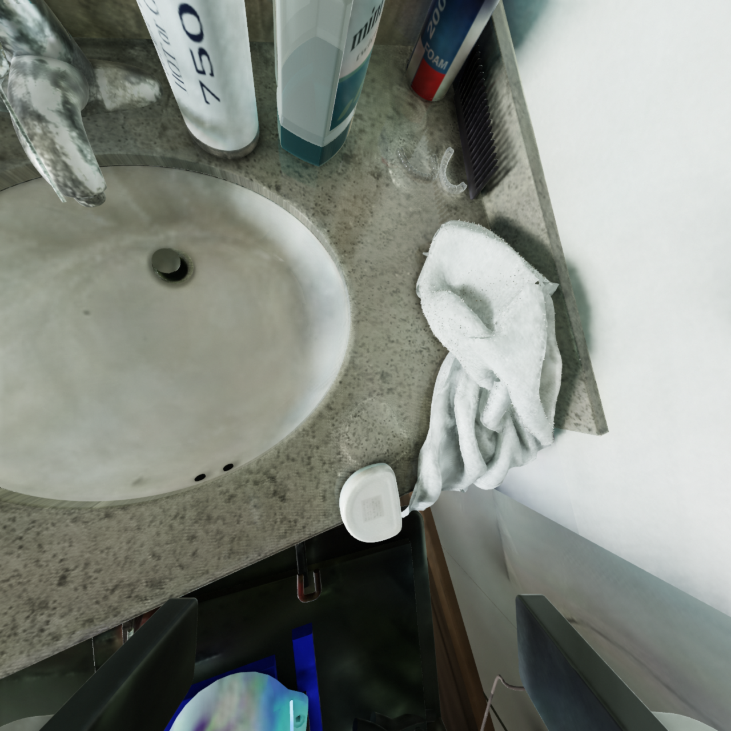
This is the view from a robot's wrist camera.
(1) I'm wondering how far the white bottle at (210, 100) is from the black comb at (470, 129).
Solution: 12.0 in
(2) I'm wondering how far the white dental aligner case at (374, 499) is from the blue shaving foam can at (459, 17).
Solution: 20.3 in
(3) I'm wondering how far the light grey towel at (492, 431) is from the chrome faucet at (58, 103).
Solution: 20.5 in
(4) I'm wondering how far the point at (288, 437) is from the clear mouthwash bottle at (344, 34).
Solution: 13.7 in
